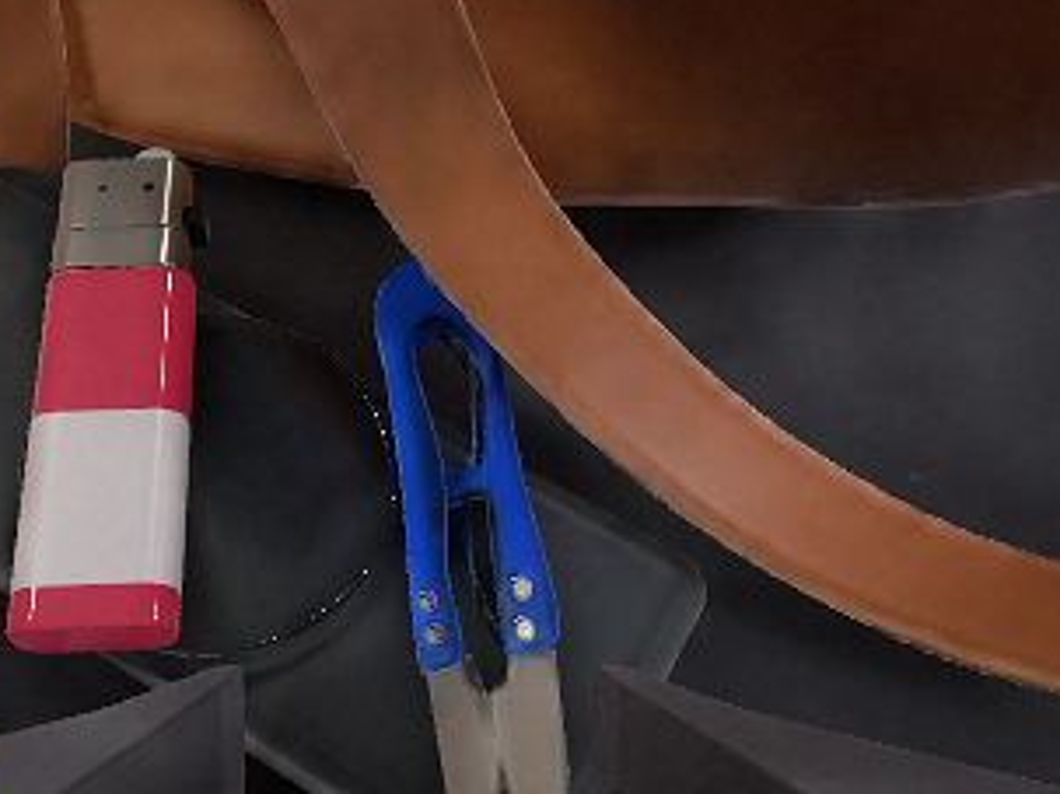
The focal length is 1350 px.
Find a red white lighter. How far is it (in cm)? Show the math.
Pixel: (131, 568)
Endpoints: (35, 395), (188, 407)
Apparent size = sqrt((188 - 35)**2 + (407 - 395)**2) = 153 px
Actual size ~ 2.3 cm
Distance = focal length * actual size / apparent size = 1350 * 2.3 / 153 = 20.3 cm
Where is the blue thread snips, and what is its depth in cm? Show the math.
Pixel: (481, 729)
Endpoints: (406, 538), (534, 522)
Apparent size = sqrt((534 - 406)**2 + (538 - 522)**2) = 129 px
Actual size ~ 1.9 cm
Distance = focal length * actual size / apparent size = 1350 * 1.9 / 129 = 19.9 cm
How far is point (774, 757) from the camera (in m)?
0.087
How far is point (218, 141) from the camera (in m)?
0.266
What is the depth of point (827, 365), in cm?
24.7
